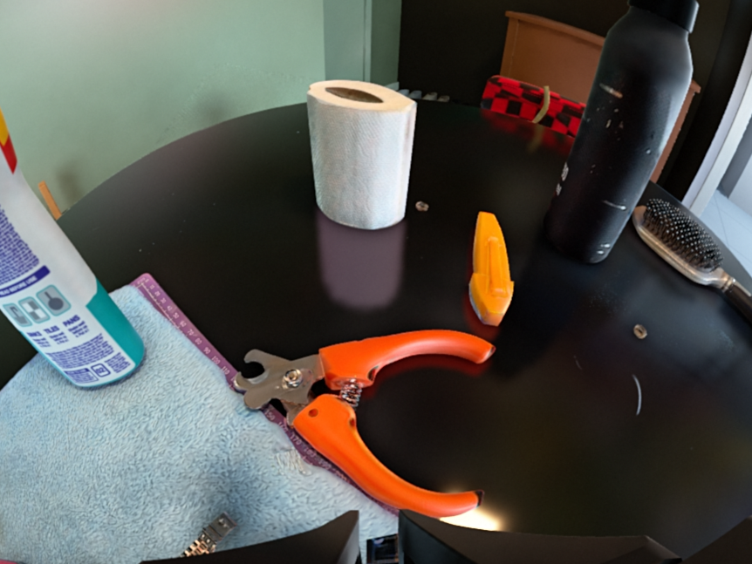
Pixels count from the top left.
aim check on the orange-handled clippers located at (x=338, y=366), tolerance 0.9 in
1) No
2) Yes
1) No
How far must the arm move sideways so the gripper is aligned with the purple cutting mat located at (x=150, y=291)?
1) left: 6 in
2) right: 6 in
1) left: 6 in
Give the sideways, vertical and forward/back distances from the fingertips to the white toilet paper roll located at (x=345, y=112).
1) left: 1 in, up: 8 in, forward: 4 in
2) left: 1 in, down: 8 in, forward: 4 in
1) left: 1 in, up: 8 in, forward: 4 in
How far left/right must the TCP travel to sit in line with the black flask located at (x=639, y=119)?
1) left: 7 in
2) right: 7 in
2) right: 7 in
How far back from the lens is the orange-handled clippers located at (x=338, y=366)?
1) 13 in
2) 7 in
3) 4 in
2) 7 in
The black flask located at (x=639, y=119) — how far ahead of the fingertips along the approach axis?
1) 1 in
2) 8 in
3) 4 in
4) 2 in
4) 2 in
